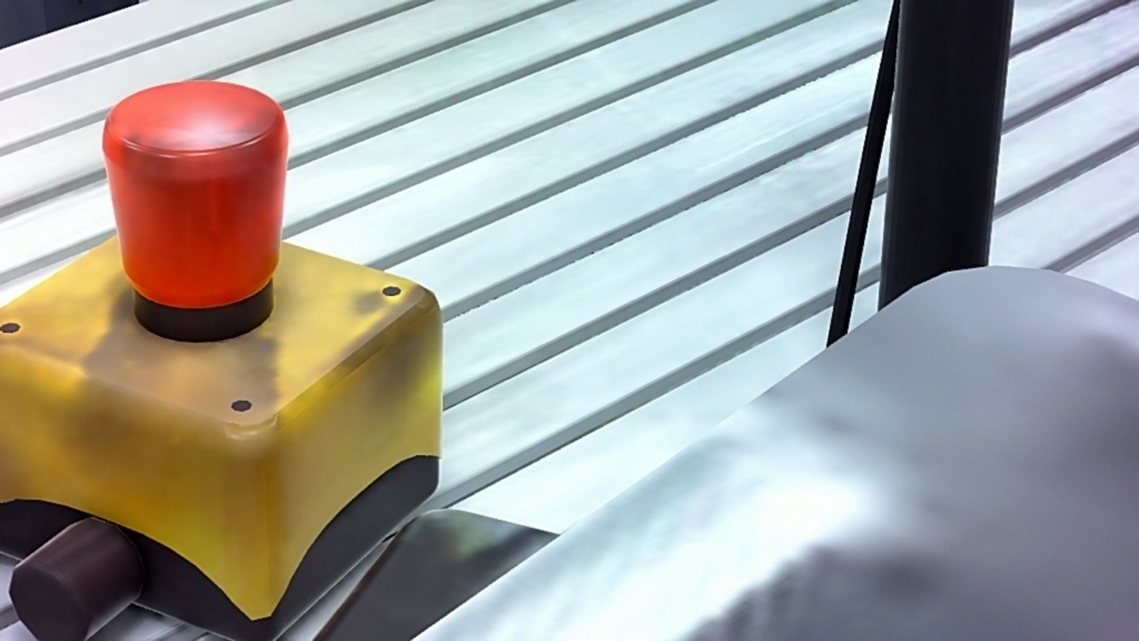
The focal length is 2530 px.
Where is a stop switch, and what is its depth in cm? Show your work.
Pixel: (168, 416)
Endpoints: (221, 82), (221, 636)
Apparent size = 636 - 82 = 554 px
Real size ≈ 11.0 cm
Depth = focal length × real size / apparent size = 2530 × 11.0 / 554 = 50.2 cm
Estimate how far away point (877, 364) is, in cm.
47.6
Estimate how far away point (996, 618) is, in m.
0.41
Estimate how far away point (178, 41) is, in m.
0.76
